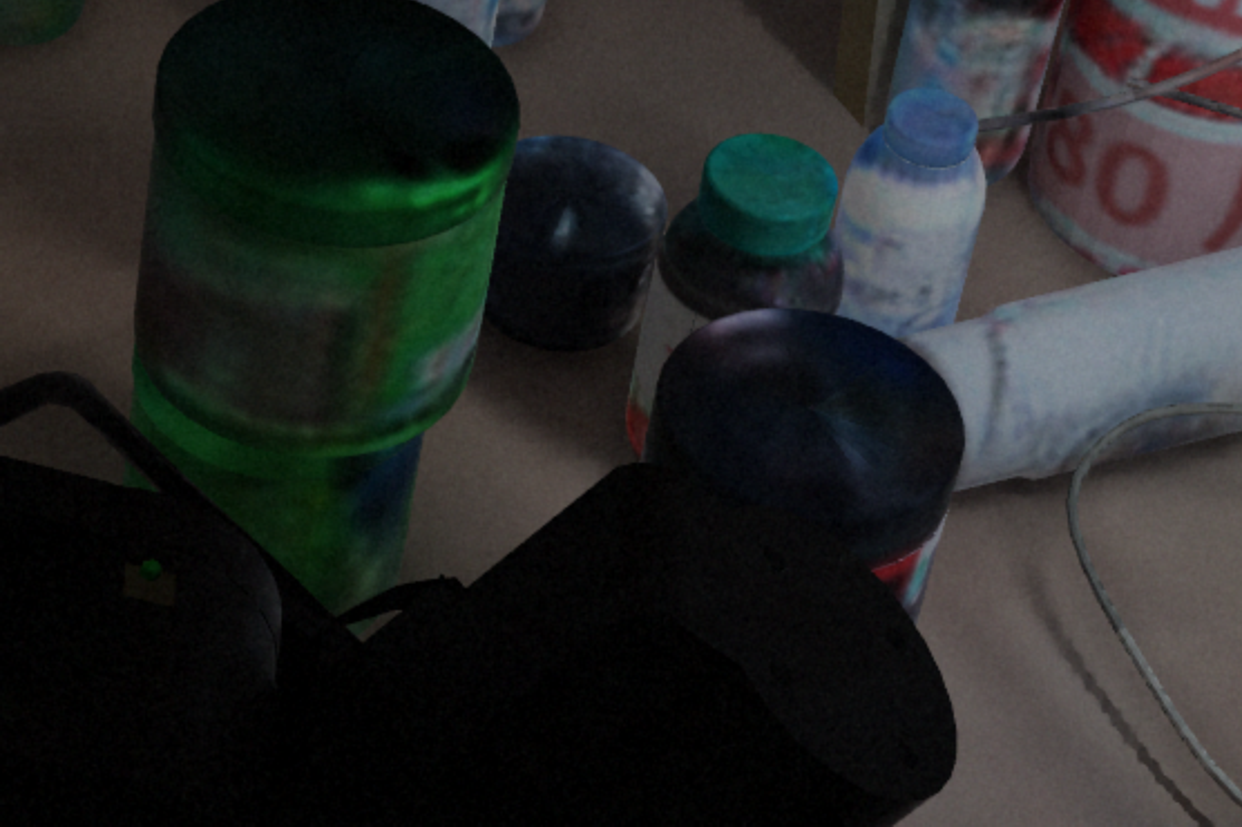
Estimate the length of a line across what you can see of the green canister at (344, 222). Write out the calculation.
True span ≈ 9.1 cm
Endpoints: (147, 200), (495, 239)
Span in pixels = √((495 − 147)² + (239 − 200)²) = 350 px
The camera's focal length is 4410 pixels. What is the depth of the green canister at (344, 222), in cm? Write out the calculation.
Depth = focal length × true span / span in pixels = 4410 × 9.1 / 350 = 114.7 cm
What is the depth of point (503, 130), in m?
1.142
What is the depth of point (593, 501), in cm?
71.5
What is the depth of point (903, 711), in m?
0.722
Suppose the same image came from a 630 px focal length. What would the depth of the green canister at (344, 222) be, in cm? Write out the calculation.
Depth = focal length × true span / span in pixels = 630 × 9.1 / 350 = 16.4 cm
